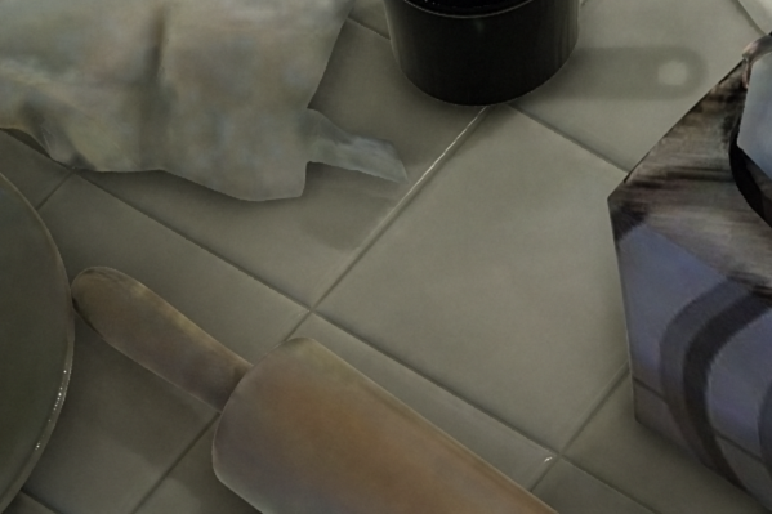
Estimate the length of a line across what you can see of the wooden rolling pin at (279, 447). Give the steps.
Real size: about 5.7 cm
Endpoints: (243, 499), (342, 359)
Size in pixels = sqrt((342 - 243)^2 + (499 - 359)^2) = 171 px
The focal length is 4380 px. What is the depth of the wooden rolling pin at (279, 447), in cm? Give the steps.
Depth = focal length * real size / size in pixels = 4380 * 5.7 / 171 = 146.0 cm
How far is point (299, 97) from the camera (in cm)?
159.1
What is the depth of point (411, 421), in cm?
145.6
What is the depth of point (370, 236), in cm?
157.0
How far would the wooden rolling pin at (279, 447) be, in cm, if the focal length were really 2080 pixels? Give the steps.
Depth = focal length * real size / size in pixels = 2080 * 5.7 / 171 = 69.3 cm
